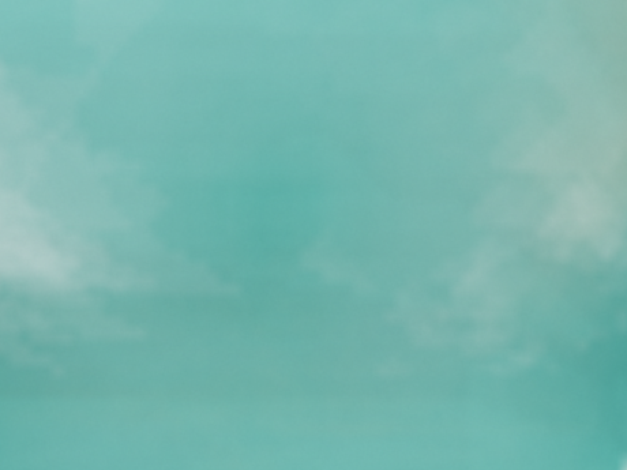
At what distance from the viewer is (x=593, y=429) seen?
0.066 meters

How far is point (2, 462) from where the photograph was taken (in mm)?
64

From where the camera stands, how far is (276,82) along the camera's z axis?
0.065m

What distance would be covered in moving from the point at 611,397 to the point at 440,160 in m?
0.021

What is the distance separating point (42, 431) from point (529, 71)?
0.139 feet

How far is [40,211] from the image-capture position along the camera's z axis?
6.4 centimetres

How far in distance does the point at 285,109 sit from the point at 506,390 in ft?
0.083

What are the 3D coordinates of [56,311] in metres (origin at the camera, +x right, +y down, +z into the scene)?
(-0.018, 0.005, 0.064)

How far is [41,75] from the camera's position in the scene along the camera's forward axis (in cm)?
6.4

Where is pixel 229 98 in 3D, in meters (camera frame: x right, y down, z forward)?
(-0.006, -0.010, 0.065)

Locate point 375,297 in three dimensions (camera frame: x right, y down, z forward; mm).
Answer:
(4, 4, 65)

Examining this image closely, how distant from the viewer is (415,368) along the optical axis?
2.58 inches

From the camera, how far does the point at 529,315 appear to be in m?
0.066

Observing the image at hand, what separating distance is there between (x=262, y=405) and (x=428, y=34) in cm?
2.9

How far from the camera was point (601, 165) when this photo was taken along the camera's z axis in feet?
0.216

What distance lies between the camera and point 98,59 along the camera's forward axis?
2.54 inches

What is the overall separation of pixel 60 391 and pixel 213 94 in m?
0.023
